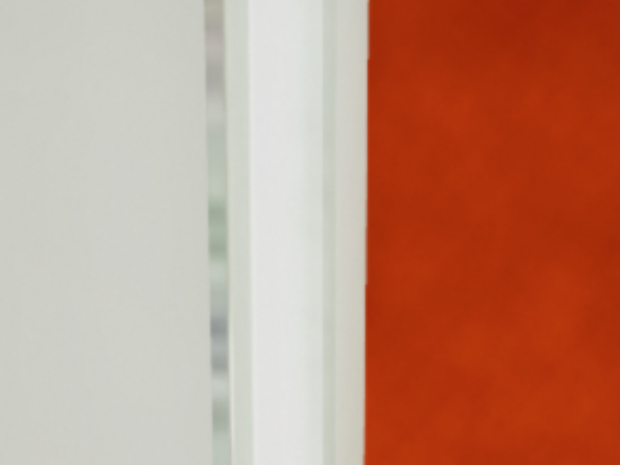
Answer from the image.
If you measured from the camera, how much farther would the surface at x=96, y=383 be than the surface at x=279, y=285? Use a full sentence.
=> The difference in camera distance, the surface at x=96, y=383 minus the surface at x=279, y=285, is 4 centimeters.
Along the viewing direction, how far away is the surface at x=13, y=47? Use a full sentence.
=> From where the picture was taken, the surface at x=13, y=47 is about 13 centimeters away.
distance camera the surface at x=480, y=37
Tell me briefly.
=> The scene depth at the surface at x=480, y=37 is 30 centimeters.
Is the surface at x=56, y=168 set back farther from the camera than the surface at x=332, y=338? Yes or no?
=> yes
